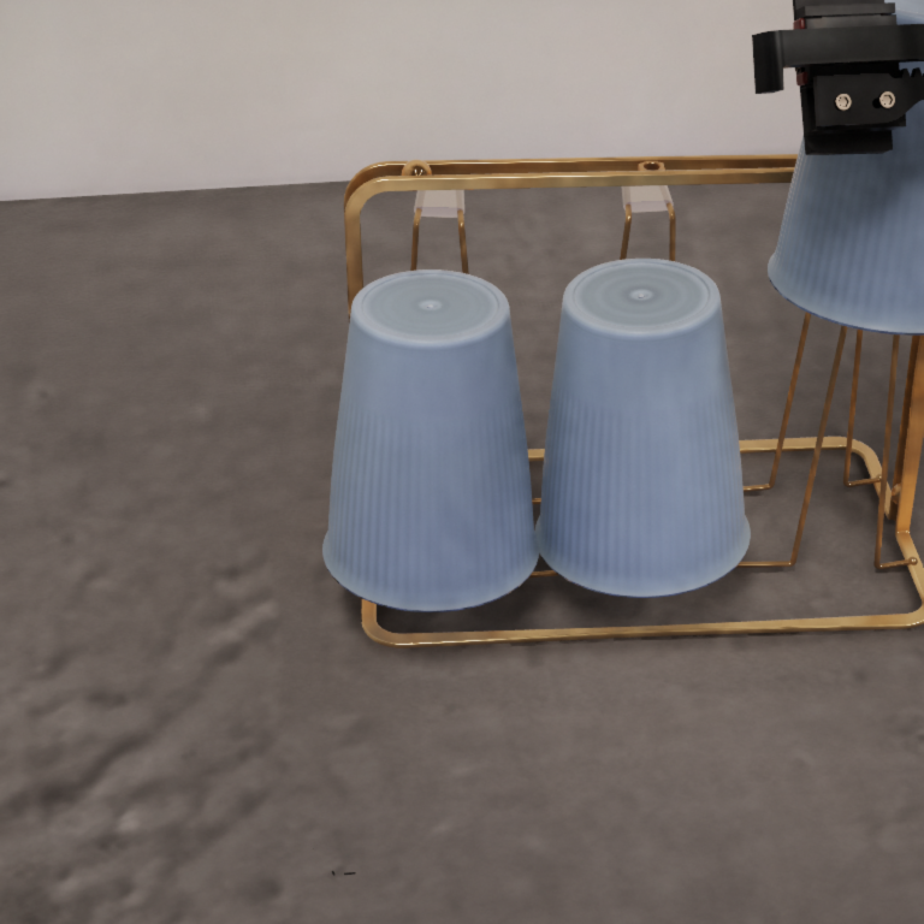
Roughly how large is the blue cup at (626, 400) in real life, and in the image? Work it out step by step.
Physical size ≈ 12.7 cm
Edges: (609, 262), (651, 597)
Size in the image = √((651 - 609)² + (597 - 262)²) = 338 px
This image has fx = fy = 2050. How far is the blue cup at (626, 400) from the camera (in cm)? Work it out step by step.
Distance from the camera = focal length · physical size / size in the image = 2050 · 12.7 / 338 = 77.0 cm
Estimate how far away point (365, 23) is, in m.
1.094
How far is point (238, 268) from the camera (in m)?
1.065
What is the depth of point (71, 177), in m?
1.125
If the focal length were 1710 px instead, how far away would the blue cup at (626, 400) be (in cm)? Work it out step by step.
Distance from the camera = focal length · physical size / size in the image = 1710 · 12.7 / 338 = 64.3 cm
